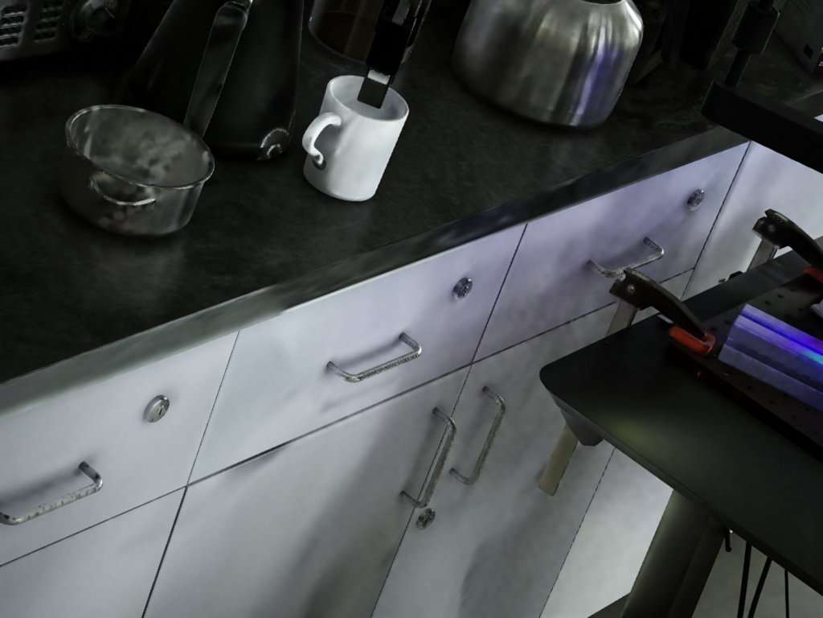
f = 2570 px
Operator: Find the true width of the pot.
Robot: It's about 0.11 m across.
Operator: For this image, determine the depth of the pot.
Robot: It's about 2.09 m away.
